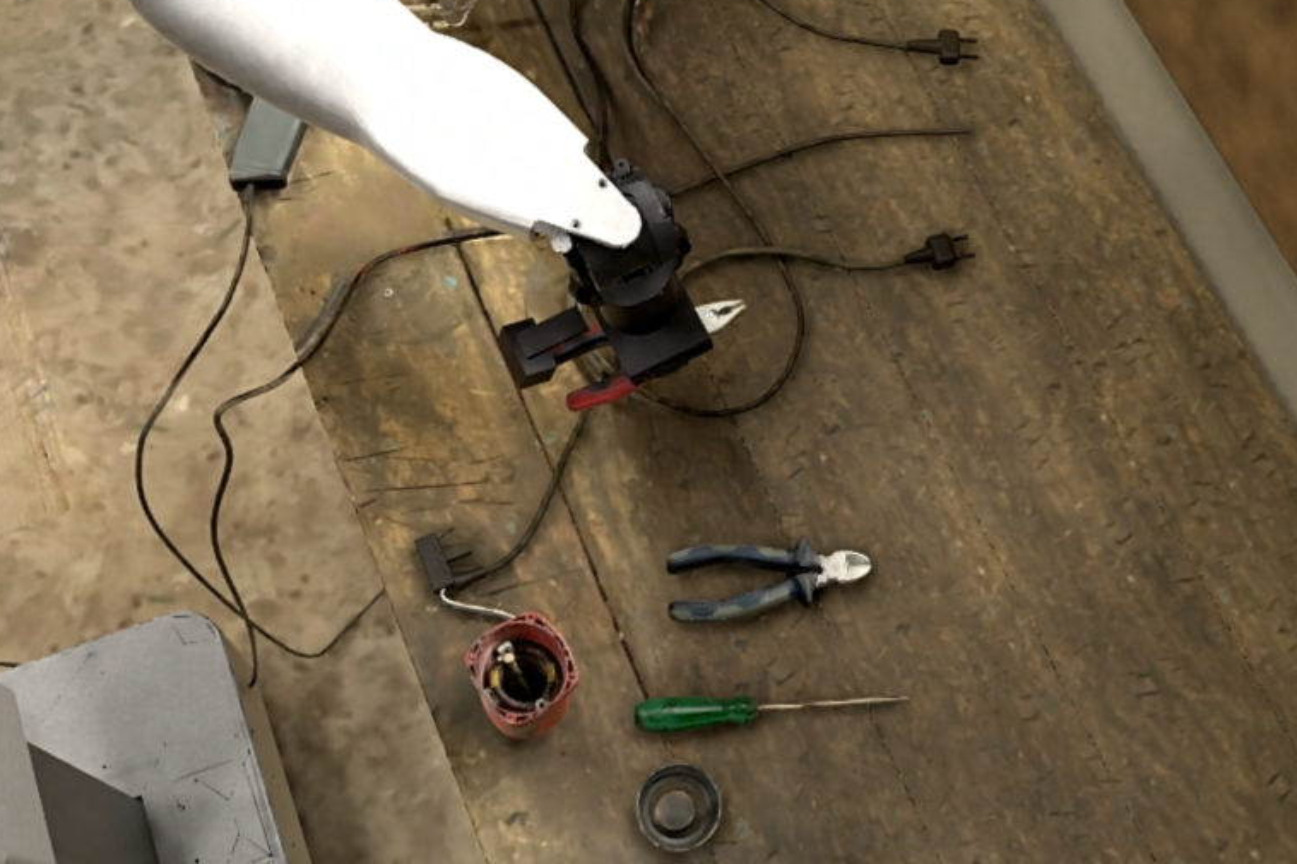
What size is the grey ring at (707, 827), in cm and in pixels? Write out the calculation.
True size ≈ 6.2 cm
Edges: (678, 763), (678, 852)
Apparent size = 852 - 763 = 89 px
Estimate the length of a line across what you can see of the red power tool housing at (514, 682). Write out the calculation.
True size ≈ 6.8 cm
Edges: (481, 699), (571, 654)
Apparent size = √((571 - 481)² + (699 - 654)²) = 101 px
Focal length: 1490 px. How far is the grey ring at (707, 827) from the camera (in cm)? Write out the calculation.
Depth = focal length × true size / apparent size = 1490 × 6.2 / 89 = 103.8 cm
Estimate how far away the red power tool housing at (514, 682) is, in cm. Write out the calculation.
Depth = focal length × true size / apparent size = 1490 × 6.8 / 101 = 100.3 cm
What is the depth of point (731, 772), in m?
1.120
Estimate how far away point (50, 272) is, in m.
2.120
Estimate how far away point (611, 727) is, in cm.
112.1
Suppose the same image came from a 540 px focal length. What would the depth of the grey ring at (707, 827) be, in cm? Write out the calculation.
Depth = focal length × true size / apparent size = 540 × 6.2 / 89 = 37.6 cm
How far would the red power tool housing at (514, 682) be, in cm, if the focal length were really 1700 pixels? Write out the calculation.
Depth = focal length × true size / apparent size = 1700 × 6.8 / 101 = 114.5 cm
